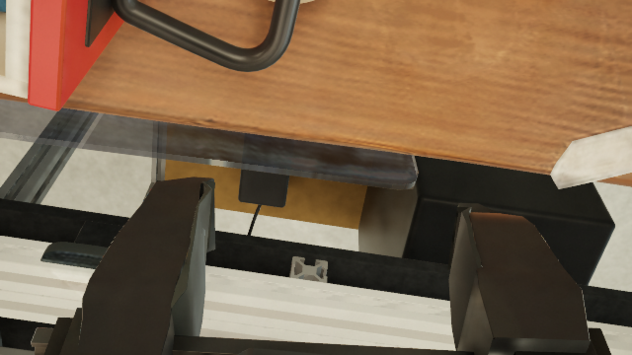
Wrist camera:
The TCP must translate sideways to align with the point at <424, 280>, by 55mm right.
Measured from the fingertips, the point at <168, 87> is 166mm away.
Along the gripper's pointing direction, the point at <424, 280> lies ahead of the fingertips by 145mm.
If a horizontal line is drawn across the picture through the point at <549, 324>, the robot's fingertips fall above it.
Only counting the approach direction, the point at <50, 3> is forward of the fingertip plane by 65mm.
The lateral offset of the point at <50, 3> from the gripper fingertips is 75mm left.
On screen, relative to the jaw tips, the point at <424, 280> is lower.
